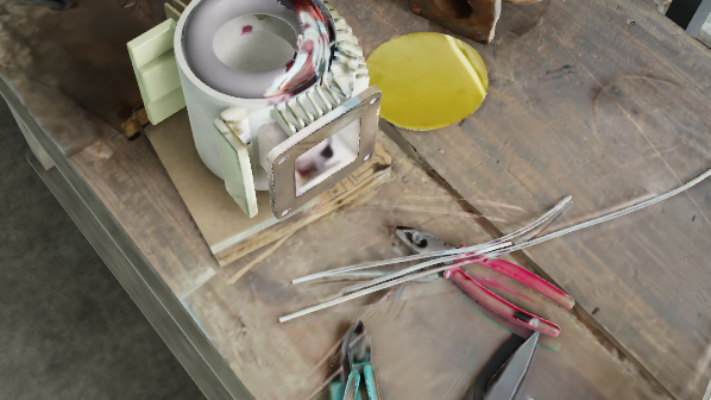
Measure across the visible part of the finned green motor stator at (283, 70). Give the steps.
Physical size ≈ 22.7 cm
Opposite edges: (192, 131), (350, 27)
Size in the image = sqrt((350 - 192)^2 + (131 - 27)^2) = 189 px
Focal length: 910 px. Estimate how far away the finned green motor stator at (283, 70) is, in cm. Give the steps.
Distance from the camera = focal length * physical size / size in the image = 910 * 22.7 / 189 = 109.3 cm
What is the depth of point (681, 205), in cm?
112.5
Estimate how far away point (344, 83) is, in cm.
103.2
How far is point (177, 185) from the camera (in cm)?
117.1
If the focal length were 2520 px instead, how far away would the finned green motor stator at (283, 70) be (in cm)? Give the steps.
Distance from the camera = focal length * physical size / size in the image = 2520 * 22.7 / 189 = 302.7 cm
